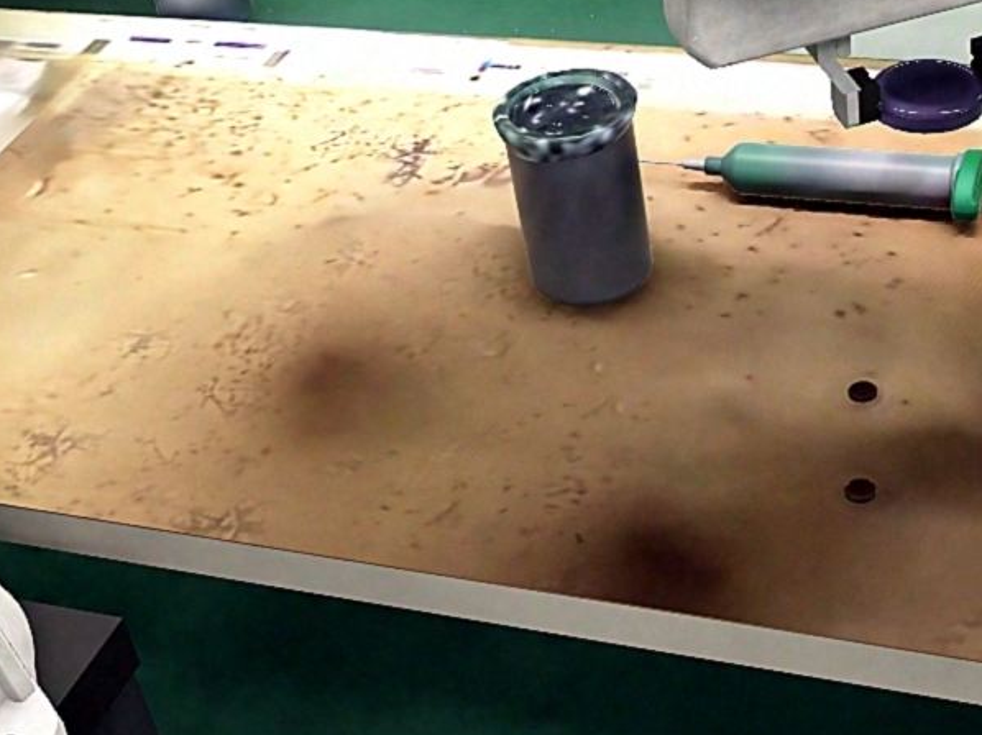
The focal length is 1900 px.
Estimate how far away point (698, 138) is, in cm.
101.1
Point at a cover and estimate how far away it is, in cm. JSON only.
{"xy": [913, 89], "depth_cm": 75.8}
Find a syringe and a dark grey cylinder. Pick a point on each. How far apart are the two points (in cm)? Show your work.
Syringe: at (793, 161), depth ≈ 93.5 cm
Dark grey cylinder: at (578, 215), depth ≈ 86.4 cm
Offset across the image ≈ 10.7 cm
Depth offset = 93.5 − 86.4 = 7.1 cm
Total distance = √(offset across the image² + depth offset²) = √(10.7² + 7.1²) = 12.8 cm
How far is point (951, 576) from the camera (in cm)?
73.0
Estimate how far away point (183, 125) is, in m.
1.085
